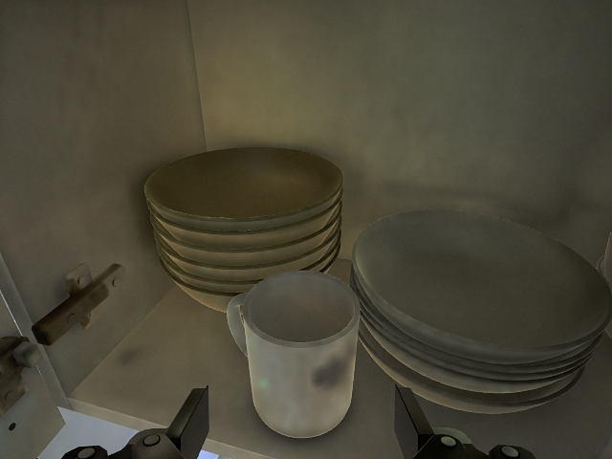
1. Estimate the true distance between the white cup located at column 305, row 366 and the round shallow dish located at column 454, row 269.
0.208 m
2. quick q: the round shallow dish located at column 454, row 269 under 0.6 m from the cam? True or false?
true
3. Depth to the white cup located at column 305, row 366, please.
0.248 m
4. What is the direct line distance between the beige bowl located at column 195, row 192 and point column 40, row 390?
0.226 m
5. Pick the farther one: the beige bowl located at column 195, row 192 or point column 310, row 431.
the beige bowl located at column 195, row 192
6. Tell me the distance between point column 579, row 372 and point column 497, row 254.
0.129 m
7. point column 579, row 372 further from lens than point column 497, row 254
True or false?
false
